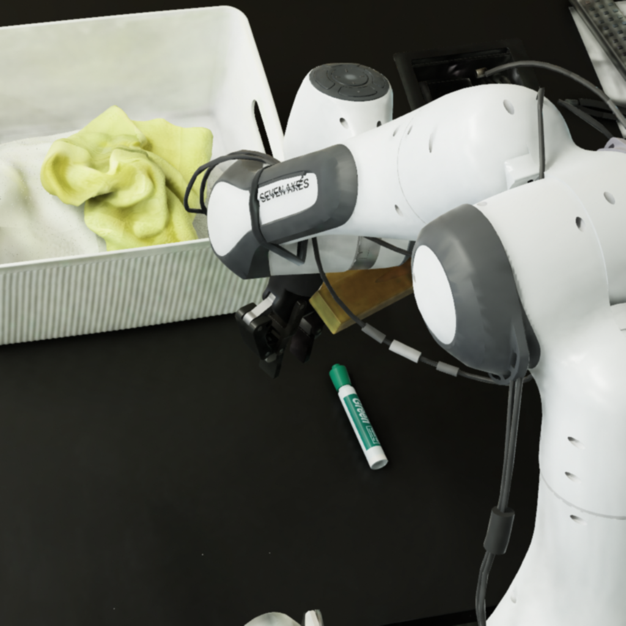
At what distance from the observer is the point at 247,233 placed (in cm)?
174.7

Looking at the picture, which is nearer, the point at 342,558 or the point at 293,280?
the point at 293,280

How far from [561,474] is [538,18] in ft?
3.903

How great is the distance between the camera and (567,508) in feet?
4.773

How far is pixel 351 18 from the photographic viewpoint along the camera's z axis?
2499mm

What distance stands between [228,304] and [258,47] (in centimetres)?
37.6

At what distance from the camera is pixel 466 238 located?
1408 mm

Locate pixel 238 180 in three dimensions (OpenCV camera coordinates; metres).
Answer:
(-0.061, -0.108, 1.765)

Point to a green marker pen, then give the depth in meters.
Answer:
(376, 456), 2.151 meters

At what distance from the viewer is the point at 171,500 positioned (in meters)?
2.114

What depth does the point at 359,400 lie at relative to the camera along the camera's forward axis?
7.244 feet

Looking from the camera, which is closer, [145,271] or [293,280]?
[293,280]

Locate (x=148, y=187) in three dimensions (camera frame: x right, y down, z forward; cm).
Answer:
(-16.4, -12.5, 215.4)

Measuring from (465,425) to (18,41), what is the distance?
1.982 feet

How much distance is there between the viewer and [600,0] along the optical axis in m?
2.539

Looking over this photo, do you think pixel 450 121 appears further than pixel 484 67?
No

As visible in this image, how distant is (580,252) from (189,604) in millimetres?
772

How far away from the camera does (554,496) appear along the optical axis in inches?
57.57
